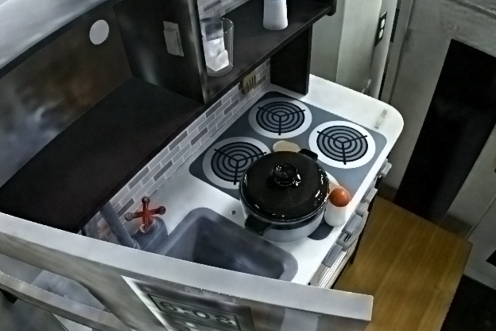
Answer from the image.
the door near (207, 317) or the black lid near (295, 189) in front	The door.
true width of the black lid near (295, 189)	12.0 cm.
